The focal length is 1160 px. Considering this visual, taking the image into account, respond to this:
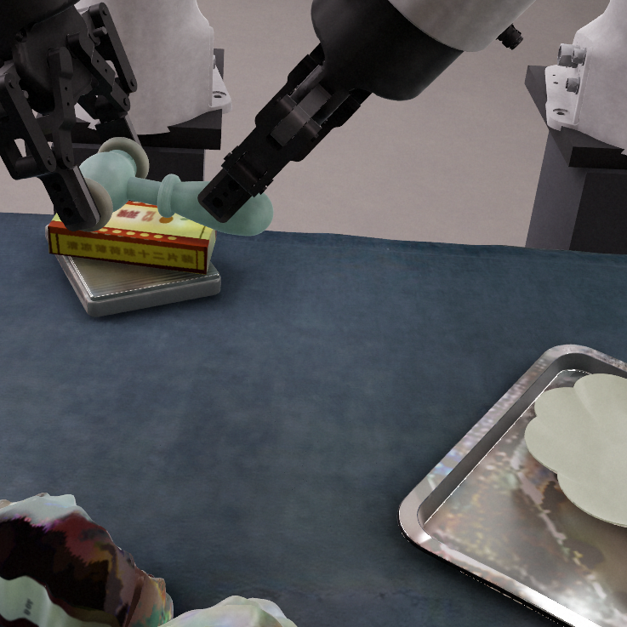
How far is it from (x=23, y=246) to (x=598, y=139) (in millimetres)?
552

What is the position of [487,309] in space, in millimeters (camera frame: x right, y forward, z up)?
(131, 882, 3)

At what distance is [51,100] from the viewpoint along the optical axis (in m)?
0.656

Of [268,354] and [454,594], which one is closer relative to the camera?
[454,594]

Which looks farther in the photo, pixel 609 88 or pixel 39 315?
pixel 609 88

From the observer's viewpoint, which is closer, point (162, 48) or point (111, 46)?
point (111, 46)

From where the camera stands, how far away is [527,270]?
93.5cm

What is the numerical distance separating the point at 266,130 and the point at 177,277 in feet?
0.959

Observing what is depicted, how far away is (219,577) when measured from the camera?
63.5 centimetres

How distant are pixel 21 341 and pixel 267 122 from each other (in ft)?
1.017

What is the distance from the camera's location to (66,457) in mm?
704

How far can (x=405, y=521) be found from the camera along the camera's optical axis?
0.664 metres

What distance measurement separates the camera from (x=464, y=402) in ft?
2.570

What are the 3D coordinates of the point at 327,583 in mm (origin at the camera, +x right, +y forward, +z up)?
(7, 639, -147)

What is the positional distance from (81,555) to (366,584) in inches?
6.32

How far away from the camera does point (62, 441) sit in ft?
2.350

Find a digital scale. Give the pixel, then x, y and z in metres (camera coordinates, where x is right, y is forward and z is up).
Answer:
(134,283), at (-0.129, 0.838, 0.022)

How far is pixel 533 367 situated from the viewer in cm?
80.4
